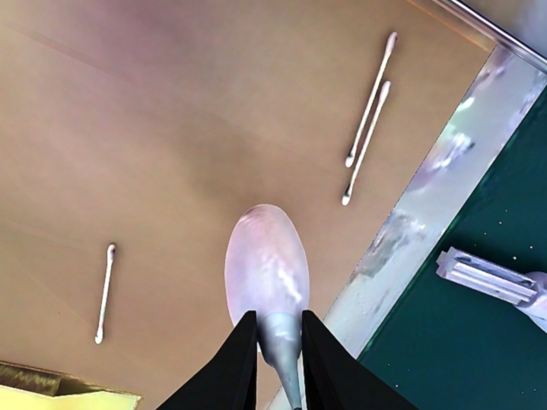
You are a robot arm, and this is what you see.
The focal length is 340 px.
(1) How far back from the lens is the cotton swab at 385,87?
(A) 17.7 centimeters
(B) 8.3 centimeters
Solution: A
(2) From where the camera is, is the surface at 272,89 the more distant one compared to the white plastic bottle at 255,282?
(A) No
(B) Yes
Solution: B
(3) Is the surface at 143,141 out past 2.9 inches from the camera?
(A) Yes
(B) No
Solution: A
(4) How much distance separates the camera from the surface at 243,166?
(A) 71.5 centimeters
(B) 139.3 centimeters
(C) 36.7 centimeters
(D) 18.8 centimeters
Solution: D
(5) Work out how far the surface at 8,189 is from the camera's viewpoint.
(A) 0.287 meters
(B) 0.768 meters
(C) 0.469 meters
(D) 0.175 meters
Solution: D
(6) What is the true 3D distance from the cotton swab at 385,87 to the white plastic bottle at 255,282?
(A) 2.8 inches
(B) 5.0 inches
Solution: B
